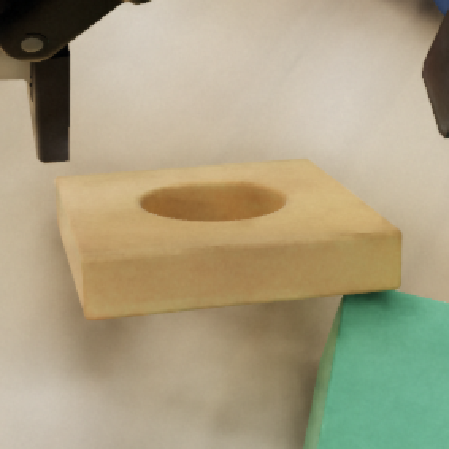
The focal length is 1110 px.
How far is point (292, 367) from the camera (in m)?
0.301
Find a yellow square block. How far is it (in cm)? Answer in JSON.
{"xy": [167, 211], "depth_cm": 30.2}
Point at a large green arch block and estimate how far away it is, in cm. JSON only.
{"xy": [433, 392], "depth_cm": 25.7}
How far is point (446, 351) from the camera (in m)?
0.265
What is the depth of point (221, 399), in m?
0.291
